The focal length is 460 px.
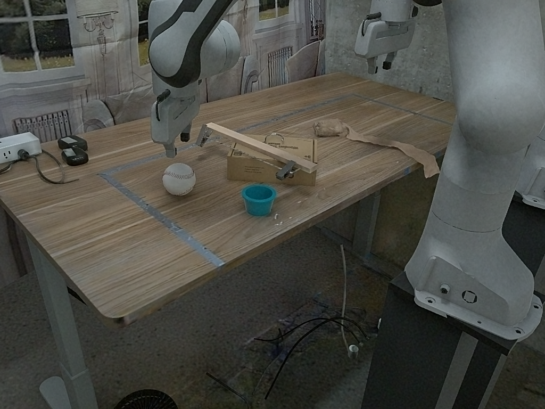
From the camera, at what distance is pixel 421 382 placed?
839mm

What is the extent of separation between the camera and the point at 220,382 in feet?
5.229

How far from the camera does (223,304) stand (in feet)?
6.355

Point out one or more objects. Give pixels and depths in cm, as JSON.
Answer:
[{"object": "white ball", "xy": [182, 178], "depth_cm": 99.4}, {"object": "blue round container", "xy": [259, 193], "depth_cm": 101.1}, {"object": "wooden hanger", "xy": [247, 143], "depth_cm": 111.8}, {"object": "beige wrap", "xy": [332, 129], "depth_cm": 136.5}]

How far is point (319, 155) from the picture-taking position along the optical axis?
125.9cm

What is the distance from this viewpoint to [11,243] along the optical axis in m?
1.299

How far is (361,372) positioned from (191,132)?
1.045m

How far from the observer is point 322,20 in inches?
73.88

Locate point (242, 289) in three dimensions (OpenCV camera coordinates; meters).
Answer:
(-0.130, 0.375, 2.023)

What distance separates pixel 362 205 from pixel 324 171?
0.997m

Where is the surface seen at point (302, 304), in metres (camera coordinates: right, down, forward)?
(0.126, 0.426, 1.958)

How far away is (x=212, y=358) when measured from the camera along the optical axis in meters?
1.689

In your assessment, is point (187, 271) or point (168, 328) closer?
point (187, 271)

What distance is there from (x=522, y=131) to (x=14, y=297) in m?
1.999

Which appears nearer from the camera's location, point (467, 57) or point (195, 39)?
point (467, 57)

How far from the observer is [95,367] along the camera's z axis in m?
1.632

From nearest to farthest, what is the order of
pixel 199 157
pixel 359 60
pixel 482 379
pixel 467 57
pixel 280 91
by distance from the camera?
1. pixel 467 57
2. pixel 199 157
3. pixel 482 379
4. pixel 280 91
5. pixel 359 60

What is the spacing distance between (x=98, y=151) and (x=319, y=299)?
1.161 m
